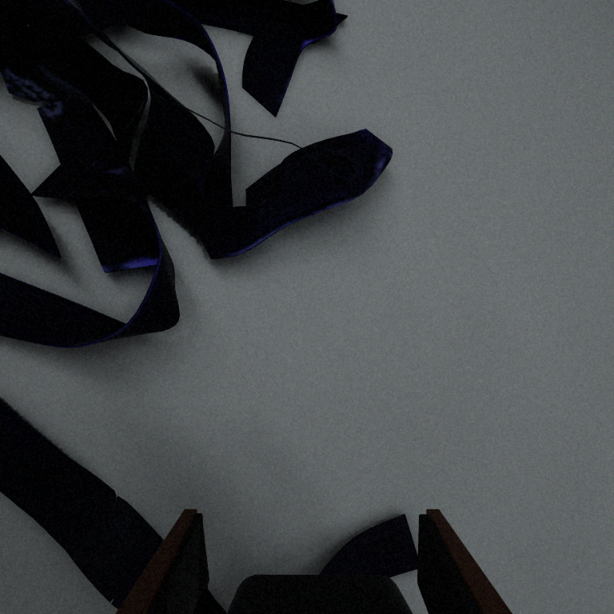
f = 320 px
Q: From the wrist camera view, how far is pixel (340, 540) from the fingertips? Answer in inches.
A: approx 6.1 inches
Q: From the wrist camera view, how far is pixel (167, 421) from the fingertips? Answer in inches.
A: approx 5.9 inches
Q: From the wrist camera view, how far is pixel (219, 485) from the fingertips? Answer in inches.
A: approx 5.5 inches
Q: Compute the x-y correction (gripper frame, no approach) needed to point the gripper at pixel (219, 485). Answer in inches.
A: left by 2.5 inches; down by 2.0 inches
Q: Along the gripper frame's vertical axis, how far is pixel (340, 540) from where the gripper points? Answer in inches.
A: down by 3.9 inches
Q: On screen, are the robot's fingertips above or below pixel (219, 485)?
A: below
